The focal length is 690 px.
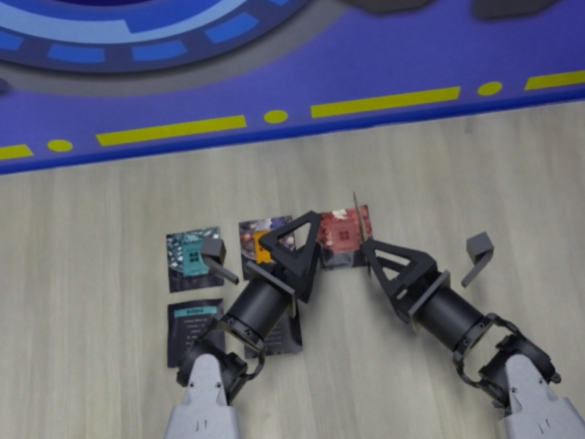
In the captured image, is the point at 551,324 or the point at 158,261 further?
the point at 158,261

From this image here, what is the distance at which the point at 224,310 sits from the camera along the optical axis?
3.219 feet

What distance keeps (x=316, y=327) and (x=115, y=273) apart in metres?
0.305

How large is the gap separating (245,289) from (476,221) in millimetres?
376

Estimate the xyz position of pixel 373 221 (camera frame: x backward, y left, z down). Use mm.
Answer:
(-1016, -118, 4)

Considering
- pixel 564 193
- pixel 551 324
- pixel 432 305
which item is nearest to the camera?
pixel 432 305

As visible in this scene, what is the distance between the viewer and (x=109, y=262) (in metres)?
1.022

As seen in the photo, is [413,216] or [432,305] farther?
[413,216]

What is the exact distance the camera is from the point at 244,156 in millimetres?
1073

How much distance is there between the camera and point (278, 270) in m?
0.906

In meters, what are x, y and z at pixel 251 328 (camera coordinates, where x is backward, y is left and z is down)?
(-0.805, 0.047, 0.127)

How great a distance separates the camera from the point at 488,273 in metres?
0.974

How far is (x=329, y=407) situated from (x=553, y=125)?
0.542 m

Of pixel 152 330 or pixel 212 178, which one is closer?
pixel 152 330

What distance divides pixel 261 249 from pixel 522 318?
376mm

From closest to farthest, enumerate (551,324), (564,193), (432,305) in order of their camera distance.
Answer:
(432,305), (551,324), (564,193)

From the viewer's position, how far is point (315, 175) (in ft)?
3.451

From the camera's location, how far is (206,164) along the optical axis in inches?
42.22

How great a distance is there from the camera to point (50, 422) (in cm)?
93.9

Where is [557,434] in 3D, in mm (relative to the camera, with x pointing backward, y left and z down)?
(-706, -271, 220)

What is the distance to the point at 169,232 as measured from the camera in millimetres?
1033

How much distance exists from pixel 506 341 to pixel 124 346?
0.515 metres

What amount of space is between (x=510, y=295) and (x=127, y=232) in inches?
22.11
